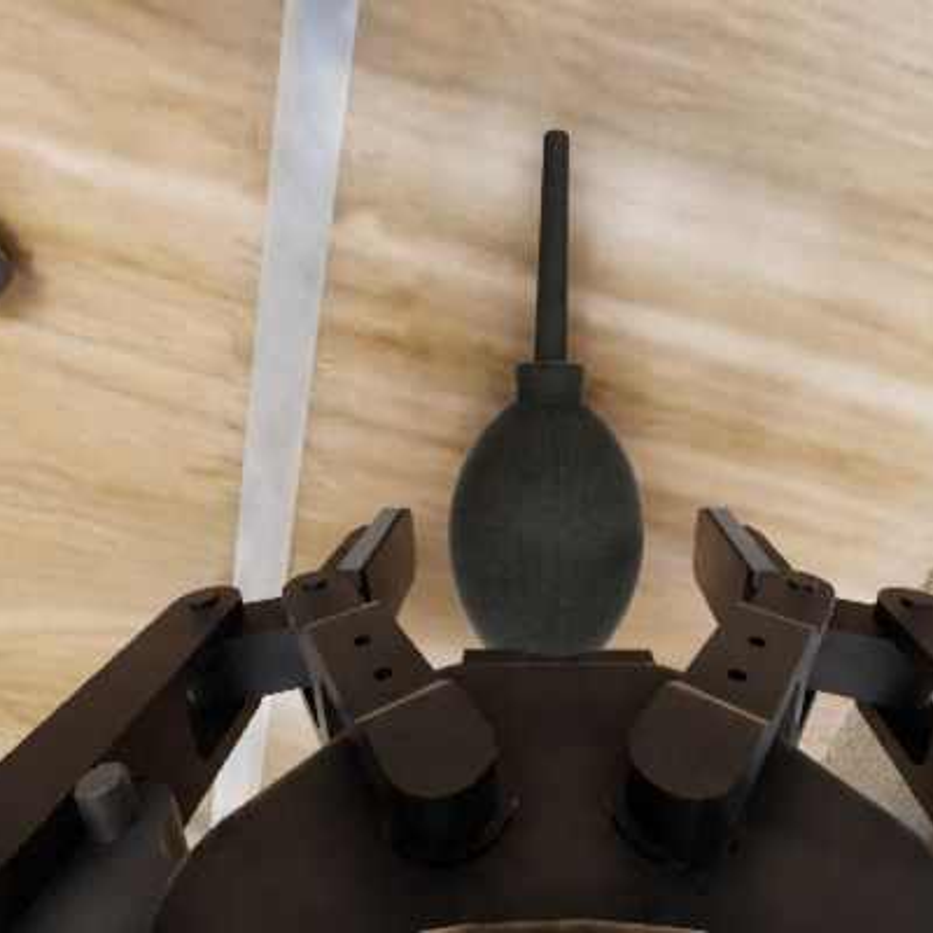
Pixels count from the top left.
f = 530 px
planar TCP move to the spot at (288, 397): 8.3 centimetres to the left / 3.5 centimetres up
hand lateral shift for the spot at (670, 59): 2.9 centimetres to the right
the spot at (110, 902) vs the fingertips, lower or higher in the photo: lower
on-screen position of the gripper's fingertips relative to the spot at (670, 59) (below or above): below
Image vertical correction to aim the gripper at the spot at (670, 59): up
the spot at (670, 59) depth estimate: 13.5 centimetres
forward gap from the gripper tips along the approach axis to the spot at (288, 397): 2.3 centimetres
